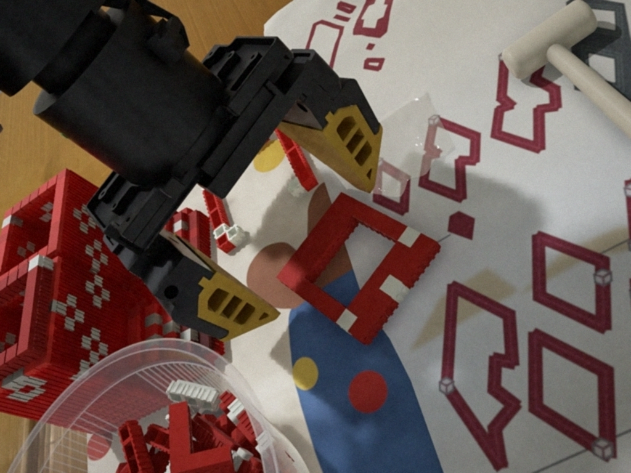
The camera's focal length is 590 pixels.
Okay, the spot at (184, 36) versus the small white plastic mallet @ (546, 36): which one's closer to the camera?
Answer: spot at (184, 36)
Quick one: the spot at (407, 199) or the spot at (366, 4), which is farther out from the camera?
Answer: spot at (366, 4)
Camera distance of the spot at (566, 9), in millimeters?
Answer: 278
